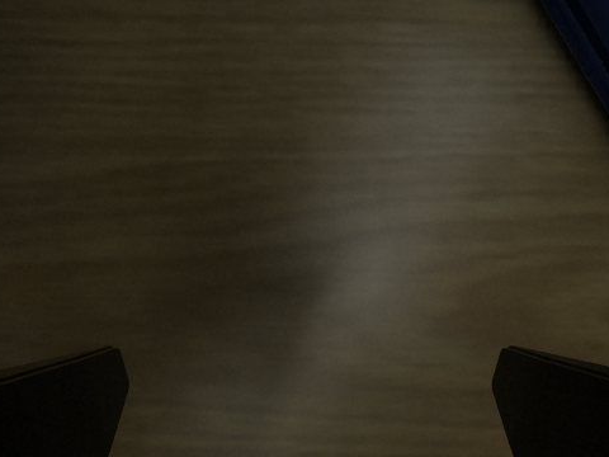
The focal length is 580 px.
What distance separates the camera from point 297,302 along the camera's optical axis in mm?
187

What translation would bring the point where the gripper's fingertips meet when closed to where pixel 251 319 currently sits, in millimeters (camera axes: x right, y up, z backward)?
(-18, -2, -72)

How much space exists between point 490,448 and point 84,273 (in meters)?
0.150

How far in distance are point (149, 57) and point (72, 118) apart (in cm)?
2.9

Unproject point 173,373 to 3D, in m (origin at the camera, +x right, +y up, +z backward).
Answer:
(-0.042, -0.046, -0.185)

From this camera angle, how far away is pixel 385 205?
0.187 meters

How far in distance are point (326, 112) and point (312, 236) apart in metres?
0.039

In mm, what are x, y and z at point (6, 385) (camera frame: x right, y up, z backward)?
(-37, -19, -71)

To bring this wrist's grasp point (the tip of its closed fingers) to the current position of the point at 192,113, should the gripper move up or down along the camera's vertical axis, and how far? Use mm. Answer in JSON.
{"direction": "up", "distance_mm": 61}

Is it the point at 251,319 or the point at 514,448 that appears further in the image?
the point at 251,319

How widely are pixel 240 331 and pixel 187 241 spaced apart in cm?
3.4

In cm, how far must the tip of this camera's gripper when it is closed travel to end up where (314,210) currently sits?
7.7

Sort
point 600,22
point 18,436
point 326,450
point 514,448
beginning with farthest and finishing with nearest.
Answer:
point 326,450, point 600,22, point 514,448, point 18,436

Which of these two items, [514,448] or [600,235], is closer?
[514,448]

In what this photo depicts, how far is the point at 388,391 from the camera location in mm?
196

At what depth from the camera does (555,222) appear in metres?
0.195

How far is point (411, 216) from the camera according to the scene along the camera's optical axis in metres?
0.188

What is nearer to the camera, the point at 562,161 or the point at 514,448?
the point at 514,448

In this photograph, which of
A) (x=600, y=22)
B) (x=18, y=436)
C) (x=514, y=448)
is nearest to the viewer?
(x=18, y=436)

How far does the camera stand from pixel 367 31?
0.583 ft

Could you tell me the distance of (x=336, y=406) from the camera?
0.194 m

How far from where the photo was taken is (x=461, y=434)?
202 millimetres

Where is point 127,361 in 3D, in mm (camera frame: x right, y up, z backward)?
(-56, -42, -182)

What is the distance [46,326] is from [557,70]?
0.181 meters

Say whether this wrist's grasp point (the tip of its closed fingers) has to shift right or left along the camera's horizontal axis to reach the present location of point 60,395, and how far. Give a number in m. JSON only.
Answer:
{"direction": "left", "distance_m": 0.037}

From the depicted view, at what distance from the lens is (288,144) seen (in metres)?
0.180

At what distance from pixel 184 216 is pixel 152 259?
1.7 centimetres
